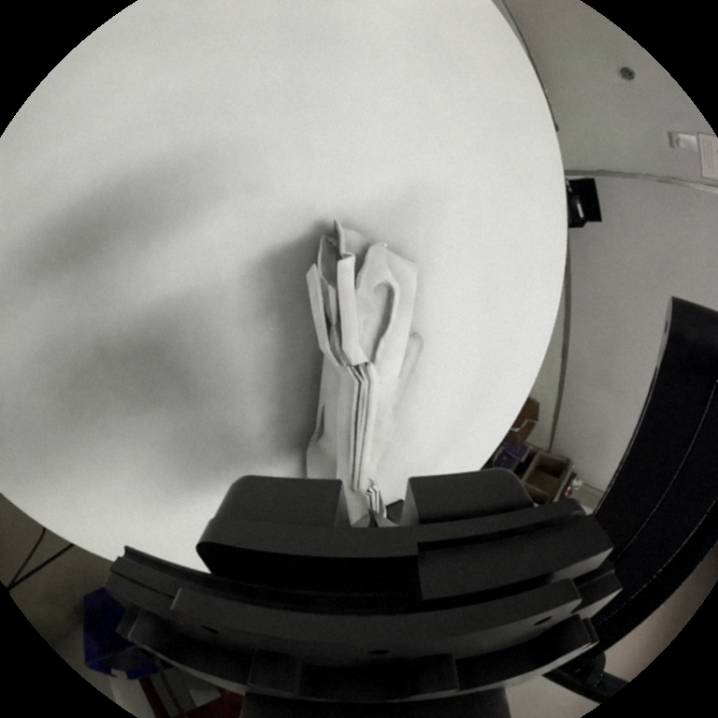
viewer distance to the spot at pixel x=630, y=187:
64.9cm
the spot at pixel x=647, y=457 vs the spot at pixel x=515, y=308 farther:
the spot at pixel x=515, y=308
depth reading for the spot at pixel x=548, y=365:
159.4cm
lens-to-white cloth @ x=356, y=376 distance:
11.0cm
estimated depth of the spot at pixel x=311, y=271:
10.3cm
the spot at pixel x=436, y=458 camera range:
31.1cm
